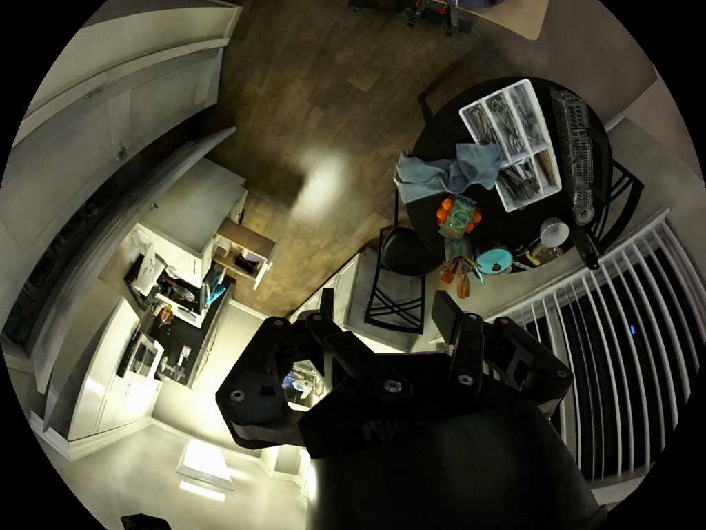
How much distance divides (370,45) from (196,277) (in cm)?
193.9

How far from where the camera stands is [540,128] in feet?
2.090

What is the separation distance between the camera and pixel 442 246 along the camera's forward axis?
120.7 centimetres

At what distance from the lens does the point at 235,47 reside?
1062 millimetres

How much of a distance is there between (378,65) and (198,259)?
1653mm

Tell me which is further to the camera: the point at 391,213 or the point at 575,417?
the point at 391,213

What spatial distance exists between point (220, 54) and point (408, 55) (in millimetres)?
1248

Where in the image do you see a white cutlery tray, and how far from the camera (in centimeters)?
(525, 92), 56.0 centimeters

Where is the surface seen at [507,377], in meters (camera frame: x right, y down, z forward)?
(0.080, 0.058, 0.103)

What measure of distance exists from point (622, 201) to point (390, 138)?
1.555m

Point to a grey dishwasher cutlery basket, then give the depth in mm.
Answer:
(566, 143), 579 mm

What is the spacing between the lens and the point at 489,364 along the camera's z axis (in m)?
0.118

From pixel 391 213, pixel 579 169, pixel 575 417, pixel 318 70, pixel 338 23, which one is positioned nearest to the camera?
pixel 579 169

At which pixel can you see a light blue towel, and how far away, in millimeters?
(422,185), 960 millimeters

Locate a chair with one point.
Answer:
(414, 257)

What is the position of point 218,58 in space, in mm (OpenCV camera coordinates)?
(-923, -1421, 1115)

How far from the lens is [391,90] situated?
1.250 m

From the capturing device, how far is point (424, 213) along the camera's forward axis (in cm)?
107.3

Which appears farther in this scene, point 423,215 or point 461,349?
point 423,215

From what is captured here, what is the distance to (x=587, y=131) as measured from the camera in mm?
468

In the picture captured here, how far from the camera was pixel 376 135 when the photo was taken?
1.510 metres
